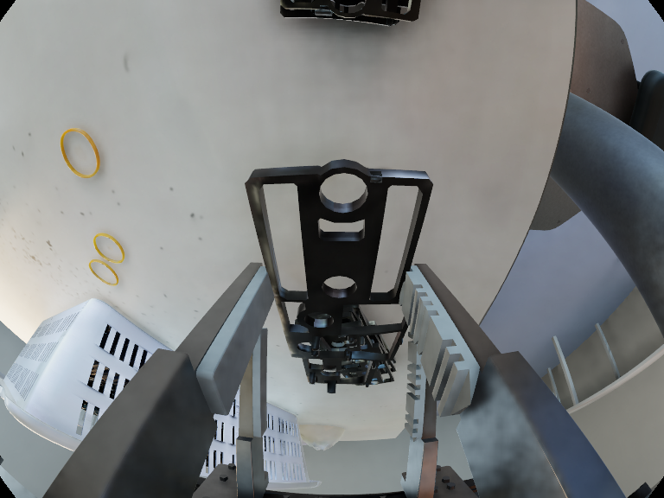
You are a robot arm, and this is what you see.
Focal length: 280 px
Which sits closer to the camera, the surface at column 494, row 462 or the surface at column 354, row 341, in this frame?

The surface at column 494, row 462.

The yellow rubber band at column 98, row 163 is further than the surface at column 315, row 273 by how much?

32 mm.

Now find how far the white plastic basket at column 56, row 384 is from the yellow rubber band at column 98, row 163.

170 mm.

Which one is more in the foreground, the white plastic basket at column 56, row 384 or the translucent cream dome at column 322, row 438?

The white plastic basket.

